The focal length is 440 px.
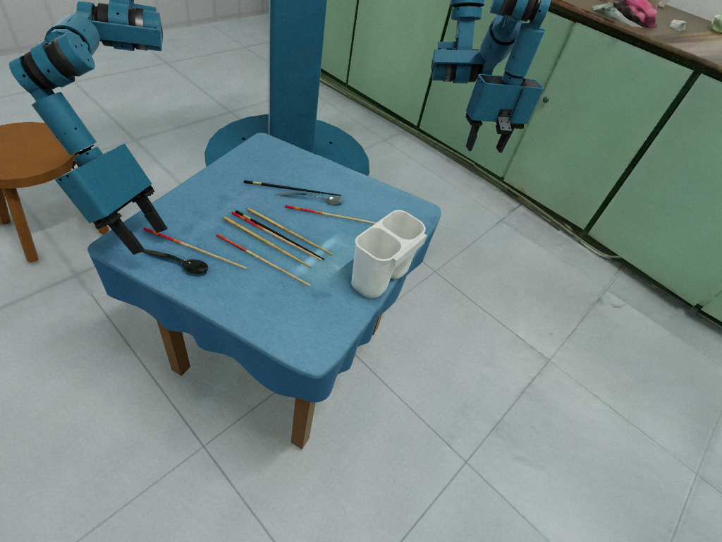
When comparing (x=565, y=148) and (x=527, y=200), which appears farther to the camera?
(x=527, y=200)

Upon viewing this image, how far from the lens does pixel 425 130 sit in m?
2.23

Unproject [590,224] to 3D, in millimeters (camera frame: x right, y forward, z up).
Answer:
(964, 1867, 197)

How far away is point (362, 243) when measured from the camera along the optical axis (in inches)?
33.10

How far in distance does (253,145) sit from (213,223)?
1.045 feet

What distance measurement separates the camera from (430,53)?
2011mm

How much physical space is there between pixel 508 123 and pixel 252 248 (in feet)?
2.03

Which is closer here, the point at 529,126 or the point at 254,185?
the point at 254,185

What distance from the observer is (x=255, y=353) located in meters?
0.79

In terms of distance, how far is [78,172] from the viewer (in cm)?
69.9

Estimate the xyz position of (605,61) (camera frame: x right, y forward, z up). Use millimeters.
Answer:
(851, 1547, 728)

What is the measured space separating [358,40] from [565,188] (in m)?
1.26

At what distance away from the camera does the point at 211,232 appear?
93.3 centimetres

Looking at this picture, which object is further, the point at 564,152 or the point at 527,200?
the point at 527,200

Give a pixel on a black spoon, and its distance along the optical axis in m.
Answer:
(199, 266), 0.862 m

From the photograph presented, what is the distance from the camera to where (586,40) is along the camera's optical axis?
1.56m

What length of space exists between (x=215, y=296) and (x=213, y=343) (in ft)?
0.34

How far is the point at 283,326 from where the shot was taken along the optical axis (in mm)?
803
